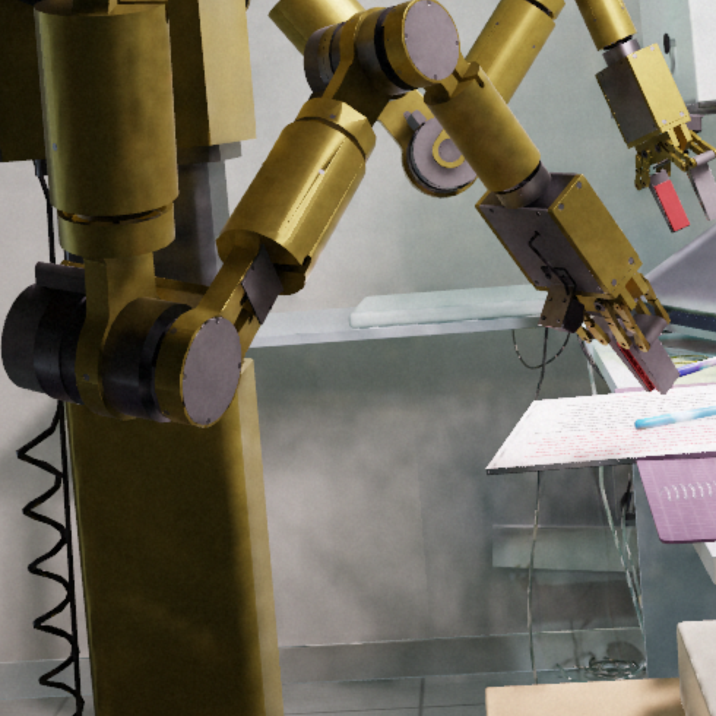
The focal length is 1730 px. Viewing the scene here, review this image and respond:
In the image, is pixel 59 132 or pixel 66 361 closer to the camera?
pixel 59 132

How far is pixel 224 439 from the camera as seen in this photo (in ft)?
4.572

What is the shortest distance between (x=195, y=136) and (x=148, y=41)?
0.255 meters

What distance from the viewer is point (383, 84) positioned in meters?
1.235

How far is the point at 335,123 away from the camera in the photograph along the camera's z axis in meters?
1.187

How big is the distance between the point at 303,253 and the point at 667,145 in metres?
0.851

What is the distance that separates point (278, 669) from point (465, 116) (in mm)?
559

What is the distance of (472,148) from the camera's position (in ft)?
4.117

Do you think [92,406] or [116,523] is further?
[116,523]

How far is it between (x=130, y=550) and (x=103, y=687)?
0.385 ft

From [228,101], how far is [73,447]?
30.8 centimetres

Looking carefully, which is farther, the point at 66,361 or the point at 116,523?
the point at 116,523

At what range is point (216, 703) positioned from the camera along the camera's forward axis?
142.5 centimetres

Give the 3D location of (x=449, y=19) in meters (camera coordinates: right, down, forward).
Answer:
(0.066, -0.244, 1.239)

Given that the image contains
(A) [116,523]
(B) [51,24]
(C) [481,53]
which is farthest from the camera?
(C) [481,53]

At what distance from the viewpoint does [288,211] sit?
1141 mm

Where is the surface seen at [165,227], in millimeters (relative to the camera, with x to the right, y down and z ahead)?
(-121, -83, 1087)

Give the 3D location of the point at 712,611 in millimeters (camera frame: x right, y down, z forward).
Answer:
(445, 317, 2210)

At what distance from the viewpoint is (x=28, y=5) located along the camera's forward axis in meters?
1.276

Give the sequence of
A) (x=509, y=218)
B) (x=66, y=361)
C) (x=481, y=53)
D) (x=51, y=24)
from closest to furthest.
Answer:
(x=51, y=24), (x=66, y=361), (x=509, y=218), (x=481, y=53)

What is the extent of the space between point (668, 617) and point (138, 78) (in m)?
1.385

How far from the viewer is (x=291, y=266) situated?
115.3 cm

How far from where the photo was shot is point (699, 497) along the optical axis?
4.054 feet
